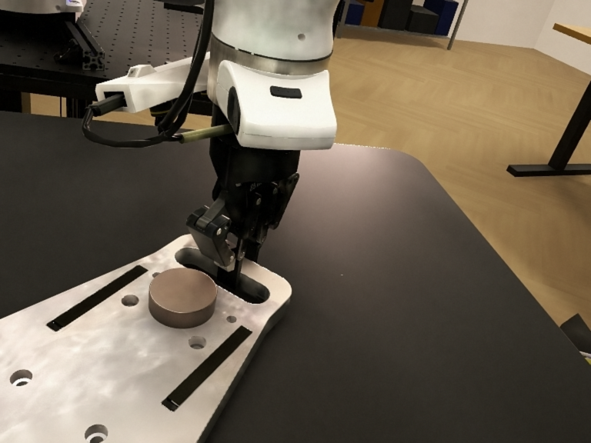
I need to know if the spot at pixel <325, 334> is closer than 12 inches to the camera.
No.
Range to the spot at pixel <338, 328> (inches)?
Approx. 19.8 inches.
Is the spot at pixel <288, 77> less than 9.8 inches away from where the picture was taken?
No.
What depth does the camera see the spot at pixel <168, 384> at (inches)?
Approx. 15.1 inches.
